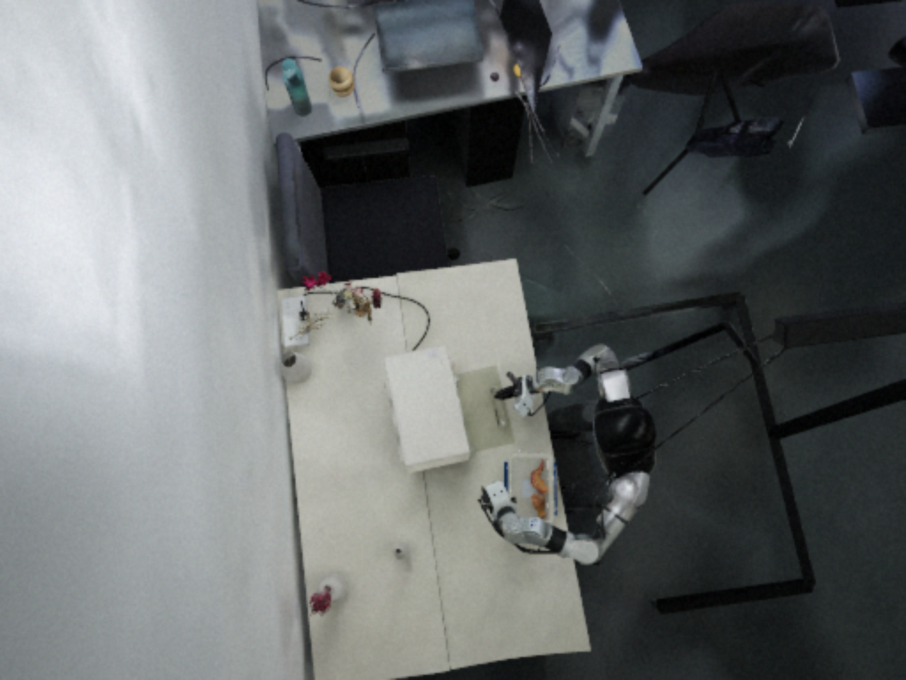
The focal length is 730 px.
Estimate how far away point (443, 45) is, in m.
2.543
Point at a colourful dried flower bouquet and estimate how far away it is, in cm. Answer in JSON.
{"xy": [353, 294], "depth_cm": 210.3}
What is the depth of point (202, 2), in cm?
181.2
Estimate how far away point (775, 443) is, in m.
2.810
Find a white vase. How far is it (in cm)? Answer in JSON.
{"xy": [298, 376], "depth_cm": 216.3}
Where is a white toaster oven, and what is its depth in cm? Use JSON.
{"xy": [423, 386], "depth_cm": 202.7}
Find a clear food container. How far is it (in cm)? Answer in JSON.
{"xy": [524, 461], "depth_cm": 215.5}
